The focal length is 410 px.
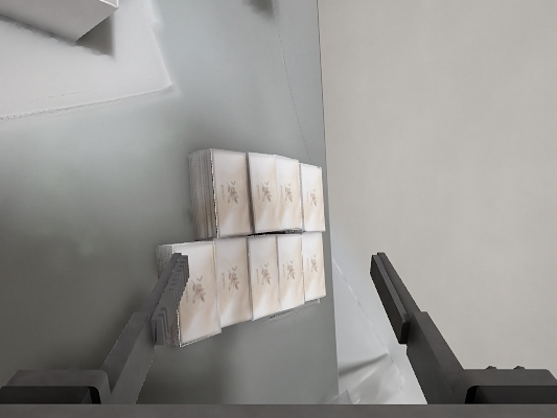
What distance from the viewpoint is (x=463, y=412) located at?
10.0 cm

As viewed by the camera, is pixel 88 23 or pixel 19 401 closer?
pixel 19 401

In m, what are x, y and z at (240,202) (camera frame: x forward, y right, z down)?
(0.442, -0.040, -0.007)

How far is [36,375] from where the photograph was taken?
0.113m

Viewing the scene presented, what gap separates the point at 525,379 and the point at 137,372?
0.390 feet

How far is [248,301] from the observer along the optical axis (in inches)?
17.42

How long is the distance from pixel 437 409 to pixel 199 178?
0.354 meters

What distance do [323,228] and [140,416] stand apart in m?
0.484

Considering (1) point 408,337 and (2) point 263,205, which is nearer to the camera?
(1) point 408,337

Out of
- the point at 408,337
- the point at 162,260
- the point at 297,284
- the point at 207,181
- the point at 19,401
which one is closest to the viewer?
the point at 19,401

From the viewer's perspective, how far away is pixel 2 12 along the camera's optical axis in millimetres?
296

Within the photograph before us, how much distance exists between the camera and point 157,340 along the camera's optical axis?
0.522ft

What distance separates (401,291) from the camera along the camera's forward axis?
176 mm

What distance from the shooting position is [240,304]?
0.433 meters

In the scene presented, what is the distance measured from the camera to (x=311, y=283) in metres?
0.544

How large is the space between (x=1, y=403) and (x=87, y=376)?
0.020 metres

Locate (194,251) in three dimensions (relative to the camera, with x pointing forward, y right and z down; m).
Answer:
(0.389, -0.079, 0.040)
